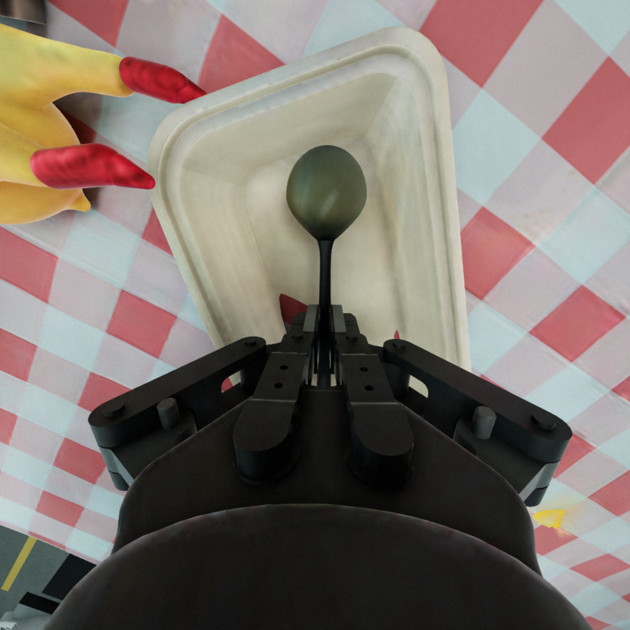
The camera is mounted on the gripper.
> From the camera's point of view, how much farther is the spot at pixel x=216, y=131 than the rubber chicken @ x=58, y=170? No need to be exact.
about 3cm
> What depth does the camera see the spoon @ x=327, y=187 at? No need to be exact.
about 12cm
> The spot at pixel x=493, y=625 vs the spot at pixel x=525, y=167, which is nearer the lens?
the spot at pixel x=493, y=625
